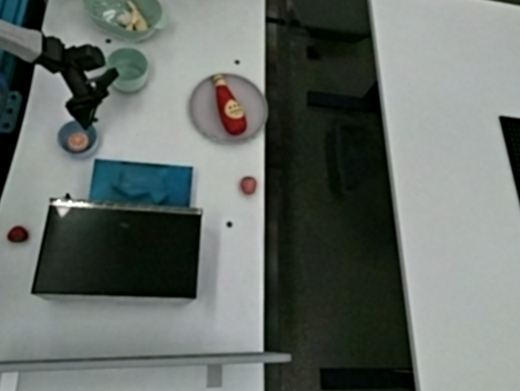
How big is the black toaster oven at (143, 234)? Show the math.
Real size: about 36.9 cm
Endpoints: (44, 227), (200, 239)
Size in pixels = sqrt((200 - 44)^2 + (239 - 227)^2) = 156 px
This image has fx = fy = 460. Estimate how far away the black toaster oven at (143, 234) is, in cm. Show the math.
Distance = focal length * real size / size in pixels = 460 * 36.9 / 156 = 108.8 cm
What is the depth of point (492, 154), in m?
1.547
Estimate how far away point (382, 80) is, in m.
1.567
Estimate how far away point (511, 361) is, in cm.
126.7
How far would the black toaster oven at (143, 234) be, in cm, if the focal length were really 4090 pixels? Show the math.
Distance = focal length * real size / size in pixels = 4090 * 36.9 / 156 = 967.4 cm
